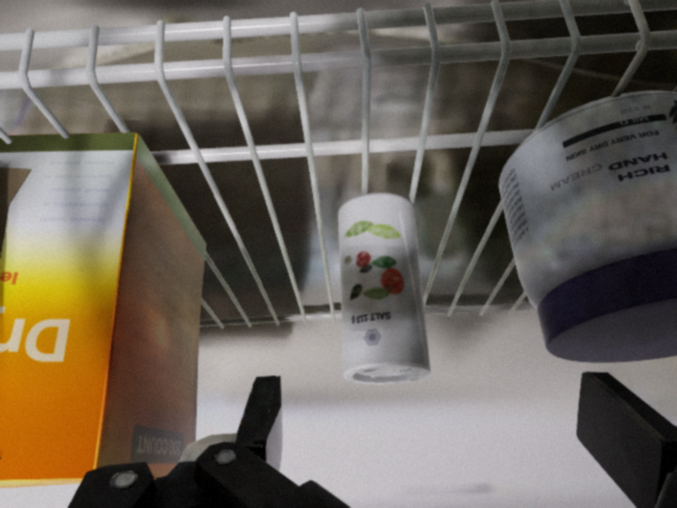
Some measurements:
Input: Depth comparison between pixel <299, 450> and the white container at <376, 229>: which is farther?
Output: pixel <299, 450>
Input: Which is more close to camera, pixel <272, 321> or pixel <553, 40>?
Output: pixel <553, 40>
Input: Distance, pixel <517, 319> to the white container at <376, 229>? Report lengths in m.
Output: 0.272 meters
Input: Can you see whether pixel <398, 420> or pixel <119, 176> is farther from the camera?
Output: pixel <398, 420>
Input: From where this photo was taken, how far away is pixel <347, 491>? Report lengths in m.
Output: 0.428 meters
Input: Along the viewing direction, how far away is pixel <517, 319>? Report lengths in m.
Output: 0.485 meters
